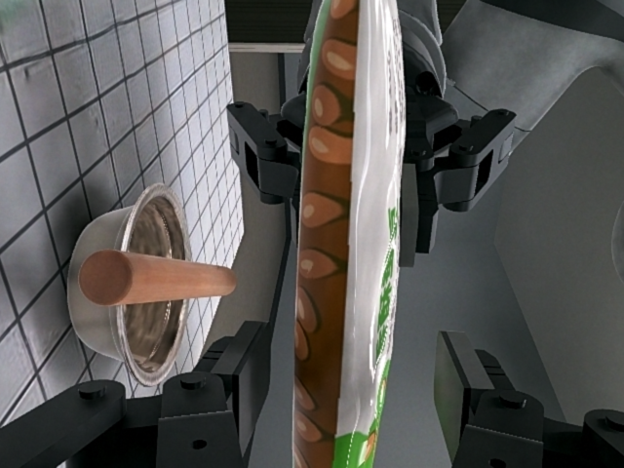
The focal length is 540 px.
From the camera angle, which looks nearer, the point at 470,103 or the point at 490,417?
the point at 490,417

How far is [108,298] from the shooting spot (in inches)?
9.86

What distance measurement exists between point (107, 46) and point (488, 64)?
26.4 cm

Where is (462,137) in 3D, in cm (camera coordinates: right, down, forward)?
(6.0, -3.8, 21.1)

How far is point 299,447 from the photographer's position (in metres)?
0.147

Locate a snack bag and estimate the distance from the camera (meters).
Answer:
(327, 353), 0.130 meters

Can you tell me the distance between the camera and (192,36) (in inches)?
23.00

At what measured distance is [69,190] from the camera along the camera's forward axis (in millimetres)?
337

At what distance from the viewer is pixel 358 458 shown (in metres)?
0.149

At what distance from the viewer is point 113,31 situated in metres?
0.392

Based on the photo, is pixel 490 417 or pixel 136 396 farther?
pixel 136 396

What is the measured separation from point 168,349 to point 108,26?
0.233 m

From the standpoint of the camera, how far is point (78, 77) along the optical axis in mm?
344

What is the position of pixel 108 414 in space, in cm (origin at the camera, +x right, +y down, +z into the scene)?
(-3.8, 3.4, 10.3)

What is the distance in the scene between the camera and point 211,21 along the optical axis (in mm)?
659

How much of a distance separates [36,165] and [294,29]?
115.7 cm

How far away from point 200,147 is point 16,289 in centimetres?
36.4

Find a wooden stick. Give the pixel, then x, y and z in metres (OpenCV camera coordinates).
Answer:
(115,266), at (-0.090, 0.015, 0.252)
